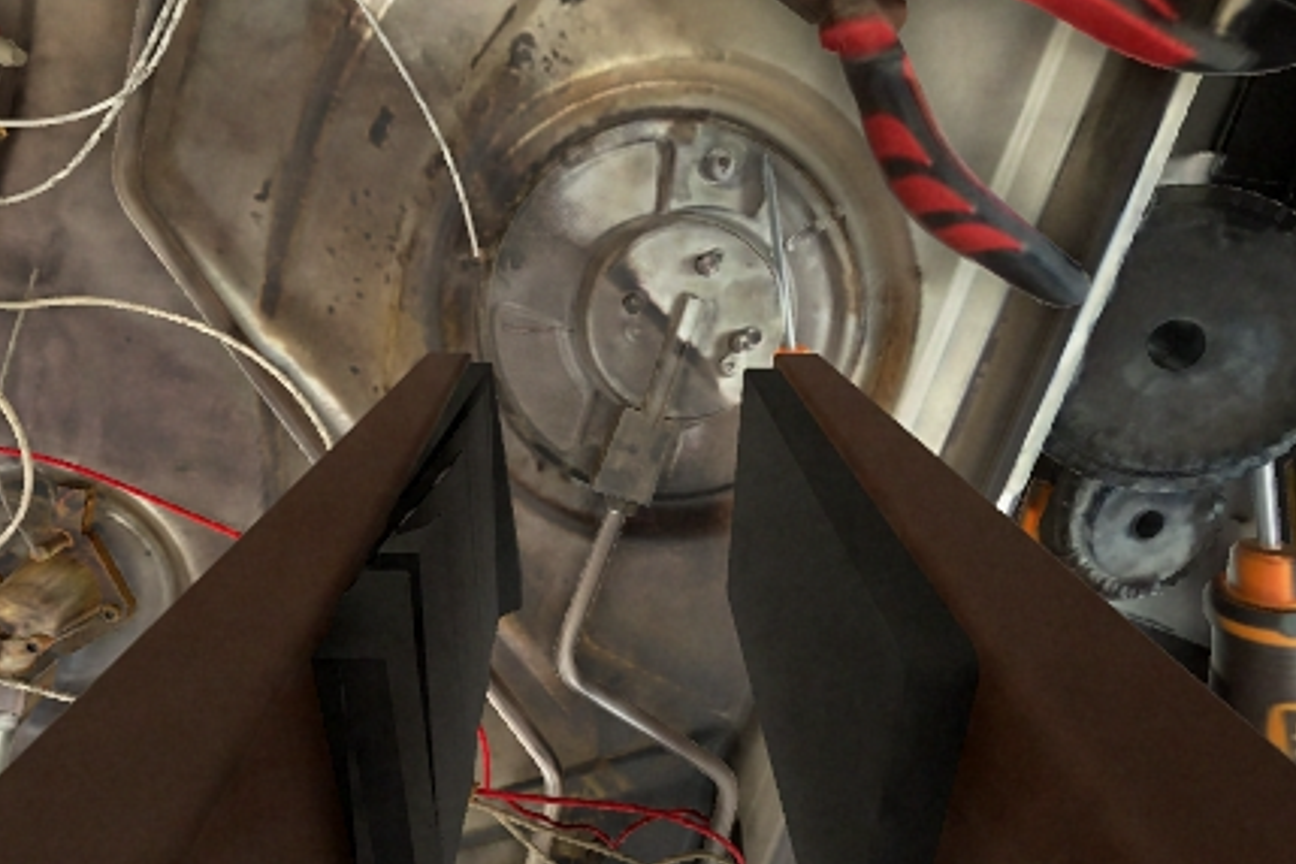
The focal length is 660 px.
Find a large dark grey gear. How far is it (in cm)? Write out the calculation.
Pixel: (1191, 379)
Edges: (1160, 492), (1284, 205)
Size in the image = sqrt((1284 - 1160)**2 + (492 - 205)**2) = 313 px
Real size ~ 8.9 cm
Distance from the camera = focal length * real size / size in the image = 660 * 8.9 / 313 = 18.8 cm
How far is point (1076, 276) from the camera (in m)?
0.179
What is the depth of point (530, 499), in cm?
22.3
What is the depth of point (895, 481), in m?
0.039
